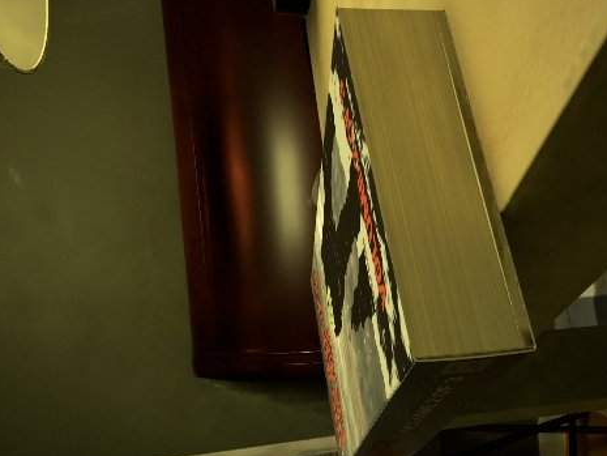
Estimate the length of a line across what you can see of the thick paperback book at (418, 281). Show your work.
True size ≈ 12.3 cm
Opposite edges: (376, 9), (441, 429)
Apparent size = √((441 − 376)² + (429 − 9)²) = 425 px
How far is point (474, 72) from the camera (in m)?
0.146
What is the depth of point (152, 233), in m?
1.823
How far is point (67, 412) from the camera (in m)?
1.791
